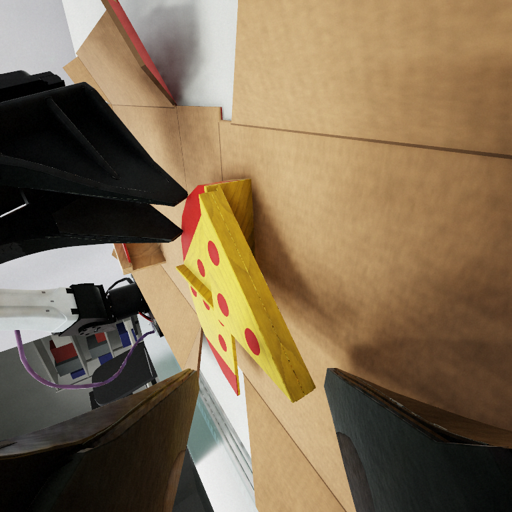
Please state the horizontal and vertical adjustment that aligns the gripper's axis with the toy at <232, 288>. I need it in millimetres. Shift 12 mm to the left and 16 mm up.
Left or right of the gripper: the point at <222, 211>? Left for the point at <222, 211>.
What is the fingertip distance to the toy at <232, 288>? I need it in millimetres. That's about 33 mm.
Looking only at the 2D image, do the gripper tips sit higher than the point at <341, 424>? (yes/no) Yes.
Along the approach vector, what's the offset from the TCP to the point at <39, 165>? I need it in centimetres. Close to 5.9 cm.
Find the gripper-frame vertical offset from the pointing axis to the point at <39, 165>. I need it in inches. The up/down offset of the point at <39, 165> from the tool axis, in gripper coordinates, is 2.4 in up.
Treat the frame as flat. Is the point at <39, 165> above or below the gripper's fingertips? The point at <39, 165> appears above the gripper's fingertips in the frame.
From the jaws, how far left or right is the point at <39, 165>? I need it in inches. Estimate: 3.9 in to the left.
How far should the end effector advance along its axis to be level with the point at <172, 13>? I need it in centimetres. Estimated 14.8 cm.
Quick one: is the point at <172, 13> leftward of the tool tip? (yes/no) Yes.
